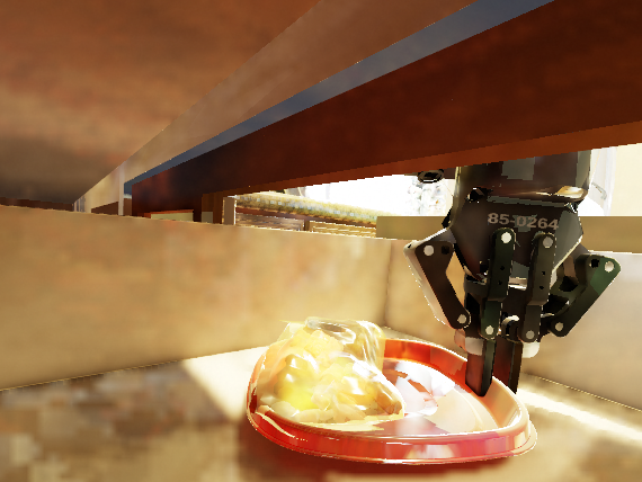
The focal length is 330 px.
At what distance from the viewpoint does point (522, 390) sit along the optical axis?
8.98 inches

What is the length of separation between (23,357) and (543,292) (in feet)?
1.01

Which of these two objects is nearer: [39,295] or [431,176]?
[39,295]

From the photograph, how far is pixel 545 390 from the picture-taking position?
0.23 metres

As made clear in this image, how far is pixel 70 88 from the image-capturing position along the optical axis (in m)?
0.12

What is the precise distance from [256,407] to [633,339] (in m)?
0.25

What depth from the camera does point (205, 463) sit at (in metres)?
0.13

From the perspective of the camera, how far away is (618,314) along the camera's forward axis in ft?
0.72

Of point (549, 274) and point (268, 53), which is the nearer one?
point (268, 53)

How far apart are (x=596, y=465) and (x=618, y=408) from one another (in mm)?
92

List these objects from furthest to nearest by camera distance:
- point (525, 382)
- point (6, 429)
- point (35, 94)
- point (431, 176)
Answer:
point (431, 176)
point (525, 382)
point (6, 429)
point (35, 94)

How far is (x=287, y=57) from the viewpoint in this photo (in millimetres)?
75

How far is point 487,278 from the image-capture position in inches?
7.76

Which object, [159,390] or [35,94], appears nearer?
[35,94]

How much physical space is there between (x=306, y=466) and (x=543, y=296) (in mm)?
164

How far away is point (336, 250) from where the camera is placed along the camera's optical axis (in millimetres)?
333

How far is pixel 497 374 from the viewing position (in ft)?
0.69

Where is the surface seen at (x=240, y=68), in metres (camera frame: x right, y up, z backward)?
(-0.021, 0.046, -0.095)

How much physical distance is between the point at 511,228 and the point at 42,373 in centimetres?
29.7

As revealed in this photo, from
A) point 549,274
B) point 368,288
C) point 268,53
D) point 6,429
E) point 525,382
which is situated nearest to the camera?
point 268,53

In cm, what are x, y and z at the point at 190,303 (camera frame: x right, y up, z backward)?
(-9.7, -4.9, -24.8)

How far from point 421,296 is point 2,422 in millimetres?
325

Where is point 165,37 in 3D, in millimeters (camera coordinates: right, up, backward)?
(-37, 48, -84)
